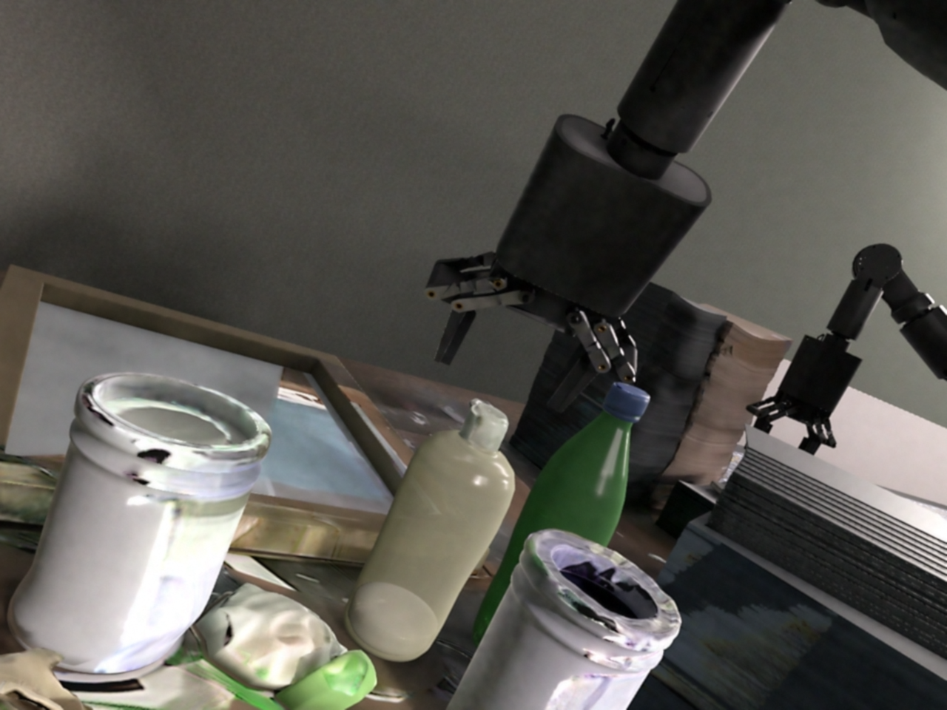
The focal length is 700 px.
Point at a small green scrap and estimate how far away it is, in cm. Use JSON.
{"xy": [337, 678], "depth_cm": 44.7}
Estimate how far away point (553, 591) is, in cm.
42.7
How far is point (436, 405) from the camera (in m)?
1.276
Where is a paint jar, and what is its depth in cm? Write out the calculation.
Pixel: (545, 626)
Endpoints: (494, 613), (642, 682)
Apparent span = sqrt((642 - 494)^2 + (682 - 613)^2) = 163 px
Real span: about 10.1 cm
Depth = focal length * real span / apparent span = 700 * 10.1 / 163 = 43.4 cm
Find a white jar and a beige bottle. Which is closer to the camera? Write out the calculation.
White jar: pixel (110, 544), depth: about 39.4 cm
Beige bottle: pixel (443, 484), depth: about 50.4 cm
Compare the depths: 39.4 < 50.4
Answer: white jar
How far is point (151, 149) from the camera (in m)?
1.114
